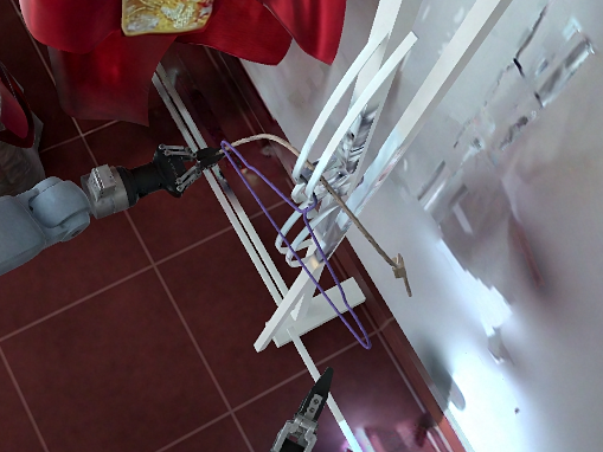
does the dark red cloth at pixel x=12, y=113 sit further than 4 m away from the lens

no

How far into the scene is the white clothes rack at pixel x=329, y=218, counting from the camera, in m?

About 1.33 m.

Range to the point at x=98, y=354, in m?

Its depth is about 1.96 m.

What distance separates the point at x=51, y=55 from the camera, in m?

1.71 m or so.

